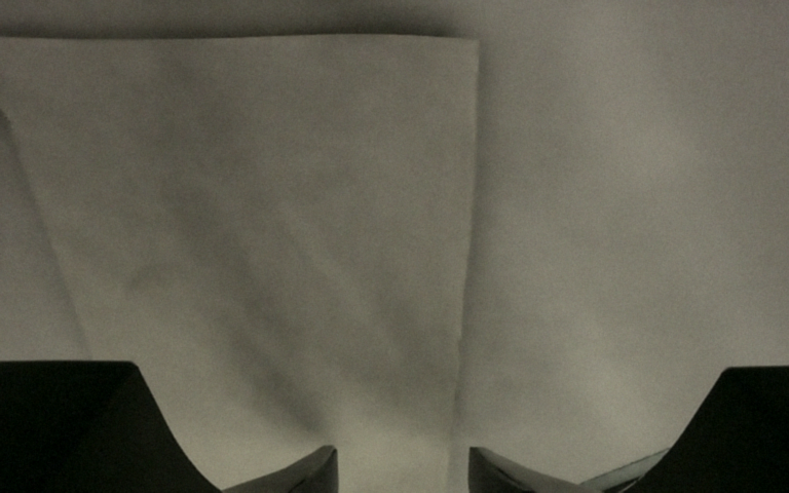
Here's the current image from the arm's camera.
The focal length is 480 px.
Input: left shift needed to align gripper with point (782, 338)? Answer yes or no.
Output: no
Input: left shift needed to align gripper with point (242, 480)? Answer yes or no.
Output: yes
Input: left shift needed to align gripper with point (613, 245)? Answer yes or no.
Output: no
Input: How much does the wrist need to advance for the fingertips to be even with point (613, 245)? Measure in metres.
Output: about 0.009 m
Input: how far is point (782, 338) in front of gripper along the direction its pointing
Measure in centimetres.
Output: about 0.9 cm
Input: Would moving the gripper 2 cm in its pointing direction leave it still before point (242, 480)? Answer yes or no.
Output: no
